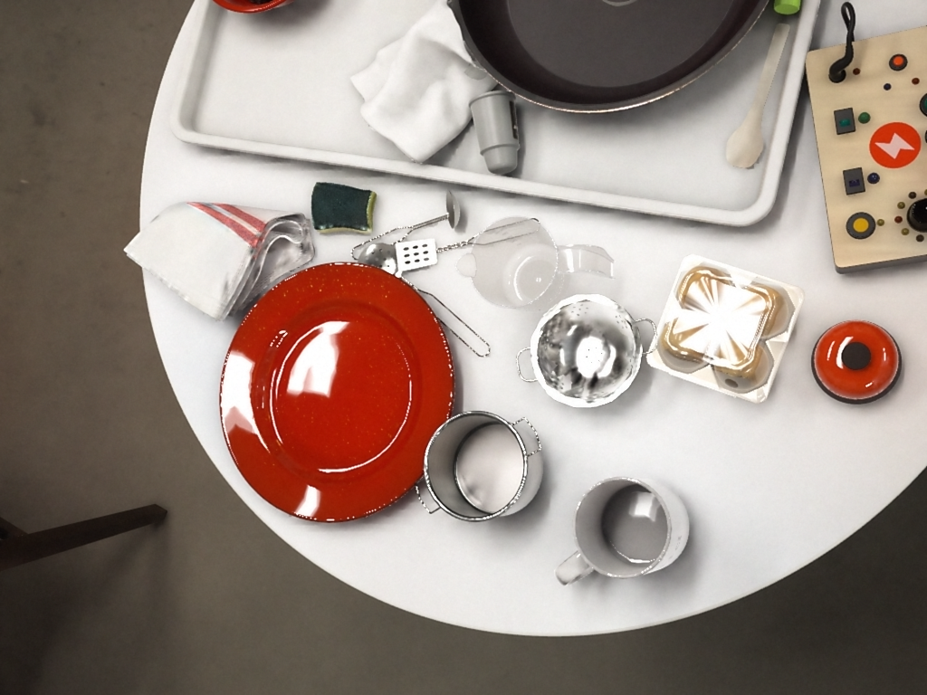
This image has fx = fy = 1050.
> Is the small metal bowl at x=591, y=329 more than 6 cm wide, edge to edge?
Yes
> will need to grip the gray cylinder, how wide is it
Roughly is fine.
4 cm
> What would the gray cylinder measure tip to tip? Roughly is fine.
8 cm
